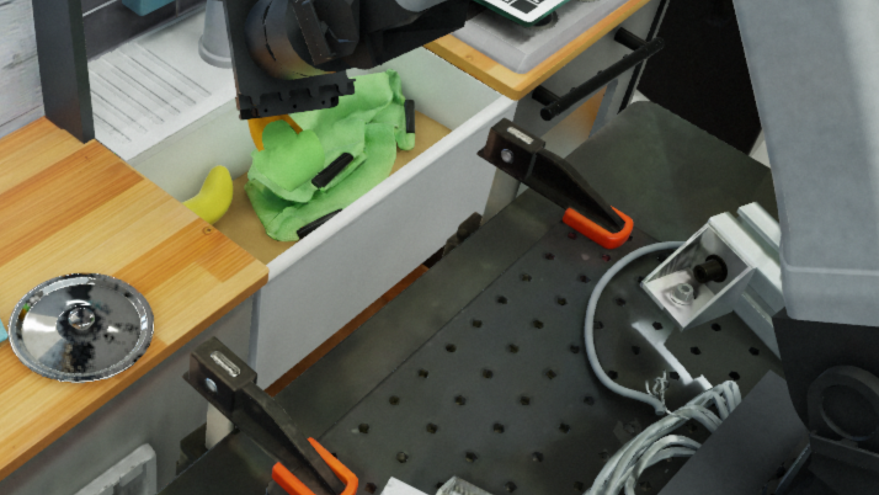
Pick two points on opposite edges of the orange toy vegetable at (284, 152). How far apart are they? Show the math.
True span ~ 4.7 cm
Edge pixels: (254, 157), (322, 147)
Apparent span = sqrt((322 - 254)**2 + (157 - 147)**2) = 69 px
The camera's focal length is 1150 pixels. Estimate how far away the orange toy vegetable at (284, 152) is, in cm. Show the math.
Depth = focal length * true span / apparent span = 1150 * 4.7 / 69 = 78.3 cm
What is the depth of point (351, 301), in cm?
101.7
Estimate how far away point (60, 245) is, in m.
0.851
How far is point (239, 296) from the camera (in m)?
0.843
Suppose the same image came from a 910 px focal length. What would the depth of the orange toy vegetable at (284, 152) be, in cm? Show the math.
Depth = focal length * true span / apparent span = 910 * 4.7 / 69 = 62.0 cm
